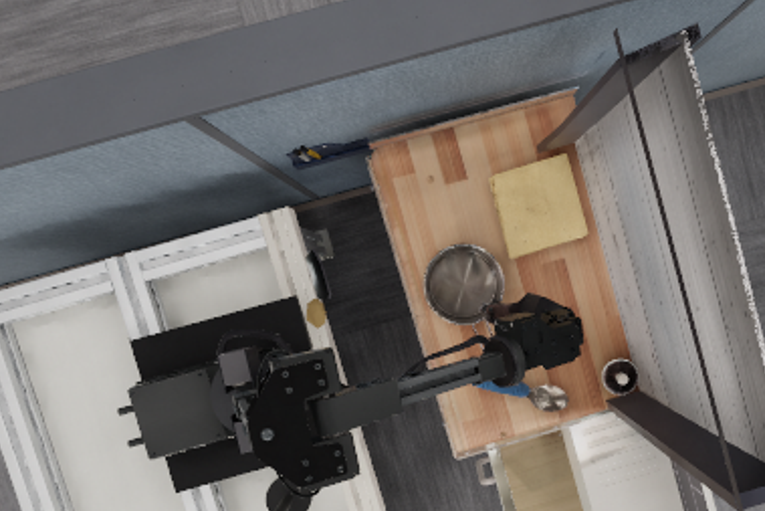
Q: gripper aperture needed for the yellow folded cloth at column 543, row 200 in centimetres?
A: 10.3 centimeters
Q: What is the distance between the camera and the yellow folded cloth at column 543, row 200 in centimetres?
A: 90.0 centimeters
